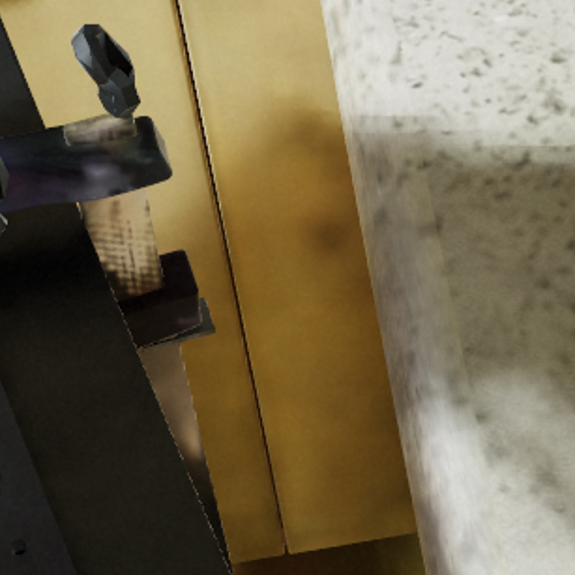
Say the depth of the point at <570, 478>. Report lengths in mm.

788 mm

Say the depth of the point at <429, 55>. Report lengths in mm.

882 mm

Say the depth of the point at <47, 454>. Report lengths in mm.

822 mm

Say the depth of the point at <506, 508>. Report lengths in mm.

785 mm

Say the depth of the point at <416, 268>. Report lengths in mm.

835 mm

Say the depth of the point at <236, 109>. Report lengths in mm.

1267 mm

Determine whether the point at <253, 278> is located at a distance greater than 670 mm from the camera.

yes

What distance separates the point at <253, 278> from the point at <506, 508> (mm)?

609 mm

